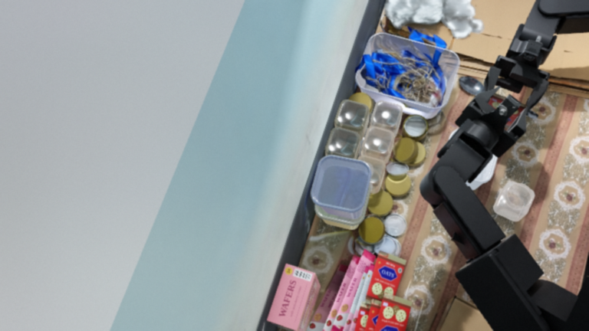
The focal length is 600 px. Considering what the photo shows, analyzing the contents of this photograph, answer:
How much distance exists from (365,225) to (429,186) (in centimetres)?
33.3

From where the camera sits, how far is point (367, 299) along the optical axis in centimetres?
123.9

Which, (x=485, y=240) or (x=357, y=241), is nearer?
(x=485, y=240)

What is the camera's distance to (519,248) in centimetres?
96.1

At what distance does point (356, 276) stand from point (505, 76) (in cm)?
50.6

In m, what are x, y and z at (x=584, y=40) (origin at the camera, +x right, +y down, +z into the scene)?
(0.679, -0.291, 1.404)

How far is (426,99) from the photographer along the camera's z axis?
53.41 inches

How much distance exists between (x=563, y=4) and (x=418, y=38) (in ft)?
1.01

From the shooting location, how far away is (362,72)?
1350mm

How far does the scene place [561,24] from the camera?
1196 millimetres

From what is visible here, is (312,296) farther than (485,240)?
Yes

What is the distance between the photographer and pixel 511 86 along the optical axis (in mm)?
1180

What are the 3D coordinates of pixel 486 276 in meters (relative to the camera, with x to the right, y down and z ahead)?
(0.297, 0.171, 0.928)

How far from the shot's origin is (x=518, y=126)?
1.04 m

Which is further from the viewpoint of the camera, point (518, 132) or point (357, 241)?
point (357, 241)

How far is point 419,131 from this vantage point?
1.36 metres

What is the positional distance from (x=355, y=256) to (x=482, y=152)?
1.240 feet
